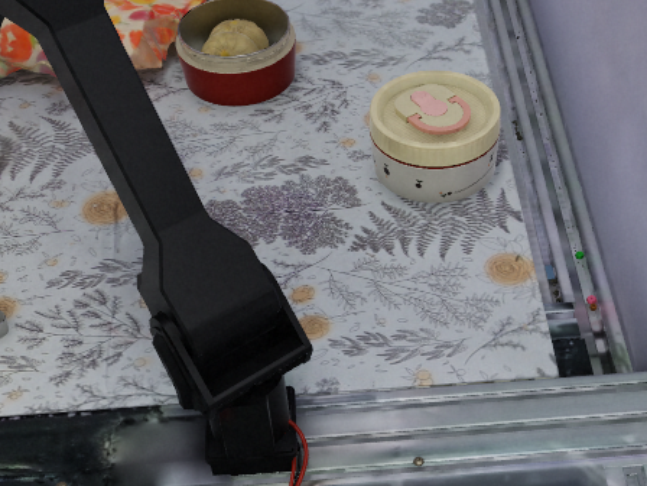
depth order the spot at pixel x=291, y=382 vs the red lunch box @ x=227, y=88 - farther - The red lunch box @ x=227, y=88.
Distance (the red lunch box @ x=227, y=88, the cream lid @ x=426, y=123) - 0.226 m.
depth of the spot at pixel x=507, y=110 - 1.152 m.
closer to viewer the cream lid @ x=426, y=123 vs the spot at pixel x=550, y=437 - The spot at pixel x=550, y=437.
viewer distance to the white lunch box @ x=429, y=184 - 1.018 m.
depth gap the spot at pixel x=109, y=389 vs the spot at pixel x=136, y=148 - 0.153 m.
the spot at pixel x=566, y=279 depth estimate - 0.970 m.
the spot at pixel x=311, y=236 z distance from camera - 1.013 m.
